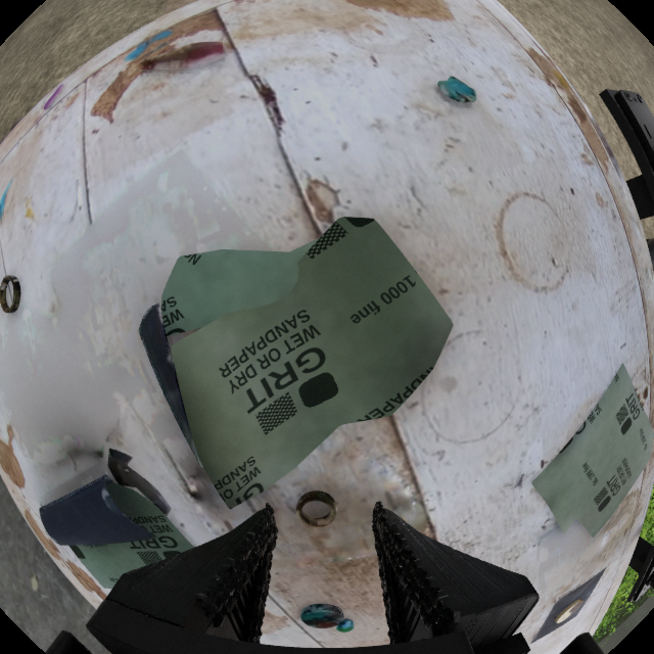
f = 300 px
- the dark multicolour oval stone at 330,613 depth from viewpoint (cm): 13
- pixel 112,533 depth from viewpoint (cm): 11
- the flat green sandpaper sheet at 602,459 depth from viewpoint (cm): 13
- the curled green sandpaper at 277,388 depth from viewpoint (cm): 12
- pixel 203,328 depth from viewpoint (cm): 12
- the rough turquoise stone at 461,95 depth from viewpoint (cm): 11
